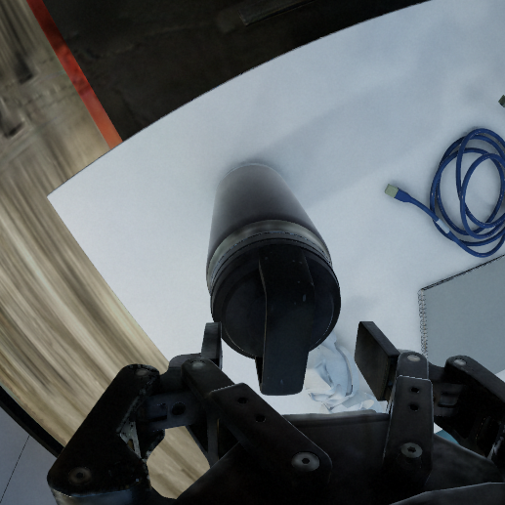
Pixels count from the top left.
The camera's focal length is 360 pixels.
- How far away from the viewer does the blue coiled cable at [445, 231] sit? Answer in cm. A rough figure will do. Write numbers in words.
- forty centimetres
- How far away from the viewer does the dark purple water bottle at [252, 196] sit? Answer in cm. A rough figure will do. Write numbers in words.
- twenty-six centimetres
- How far away from the viewer does point [361, 187] sit? Answer in cm. A rough figure will do. Write numbers in words.
- forty centimetres
- How far away from the viewer does point [414, 21] sit? Answer in cm. A rough figure will do. Write numbers in words.
- thirty-one centimetres
- How far away from the viewer does point [499, 204] sit? Answer in cm. A rough figure will do. Write numbers in words.
- forty centimetres
- how much do we translate the arm in the plane at right angles to the fingers to target the dark purple water bottle at [252, 196]
Answer in cm. A rough figure will do. Write numbers in words.
- one centimetre left, six centimetres up
- What vertical correction in the tool frame aligns the tool tip with point [361, 187]? Answer in cm. A rough figure will do. Write numbers in words.
- six centimetres up
